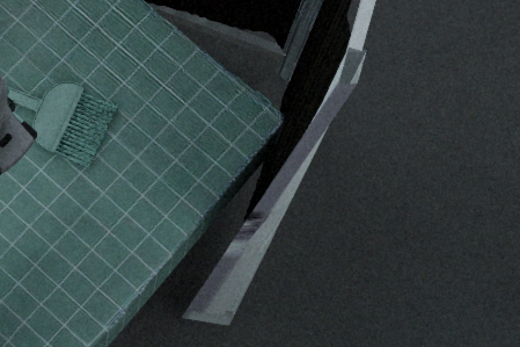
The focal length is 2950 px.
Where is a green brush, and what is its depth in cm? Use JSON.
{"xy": [66, 95], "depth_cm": 456.3}
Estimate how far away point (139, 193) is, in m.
4.534
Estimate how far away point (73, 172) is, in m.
4.539
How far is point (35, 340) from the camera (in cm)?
447.3
